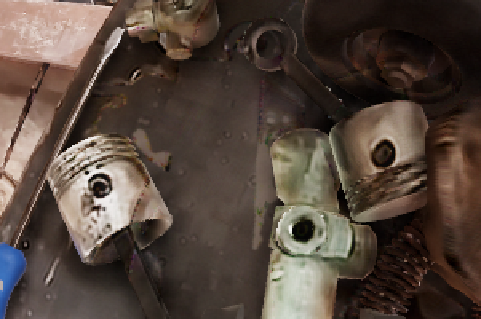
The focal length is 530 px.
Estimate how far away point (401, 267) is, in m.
0.253
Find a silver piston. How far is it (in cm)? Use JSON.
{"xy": [104, 228], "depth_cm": 23.5}
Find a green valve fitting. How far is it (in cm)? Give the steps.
Location: (334, 252)
Edge pixels: (271, 232), (377, 237)
Size in the image = sqrt((377 - 271)^2 + (237 - 232)^2) = 106 px
True size ≈ 5.2 cm
Distance from the camera = focal length * true size / size in the image = 530 * 5.2 / 106 = 26.0 cm
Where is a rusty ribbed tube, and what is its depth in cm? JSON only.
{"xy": [392, 270], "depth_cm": 25.3}
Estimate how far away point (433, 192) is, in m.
0.224
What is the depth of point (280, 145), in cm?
26.9
